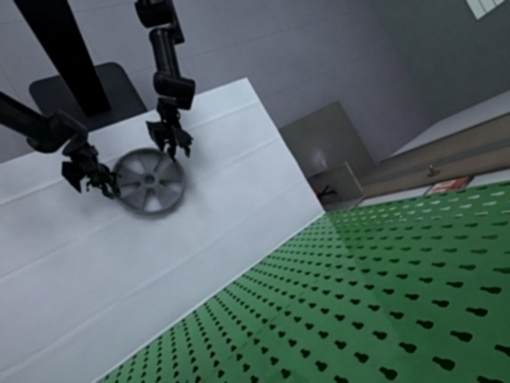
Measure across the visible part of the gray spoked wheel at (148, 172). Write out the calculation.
Real span ≈ 29.0 cm
Endpoints: (148, 147), (148, 215)
Span in pixels = 215 - 147 = 68 px
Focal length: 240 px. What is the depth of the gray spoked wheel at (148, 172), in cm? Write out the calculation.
Distance from the camera = focal length · real span / span in pixels = 240 · 29.0 / 68 = 102.4 cm
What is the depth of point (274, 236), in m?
1.209
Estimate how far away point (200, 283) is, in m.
1.047
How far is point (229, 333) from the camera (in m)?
0.677
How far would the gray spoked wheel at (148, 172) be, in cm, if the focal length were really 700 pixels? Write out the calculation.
Distance from the camera = focal length · real span / span in pixels = 700 · 29.0 / 68 = 298.5 cm
